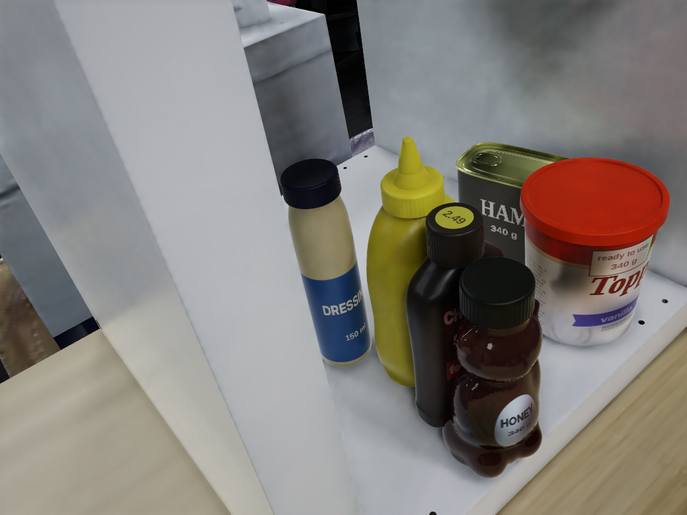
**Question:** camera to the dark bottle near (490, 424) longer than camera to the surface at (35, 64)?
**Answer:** yes

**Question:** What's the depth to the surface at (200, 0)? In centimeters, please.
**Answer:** It's 13.4 cm away.

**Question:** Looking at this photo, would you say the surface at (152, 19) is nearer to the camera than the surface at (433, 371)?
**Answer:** yes

